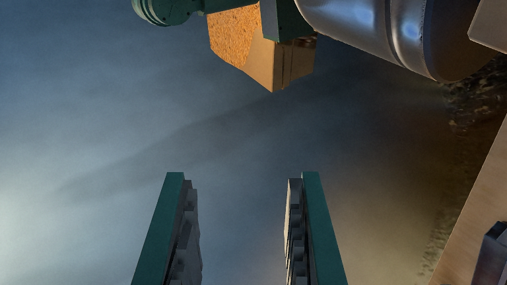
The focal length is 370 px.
> to reach point (480,280) do the jaws go right? (yes/no)
Yes.
> Point (332,14) sideways from the fingers: how far?
Right by 0.068 m.
> side-to-side offset of point (357,8) from fingertips
Right by 0.081 m.
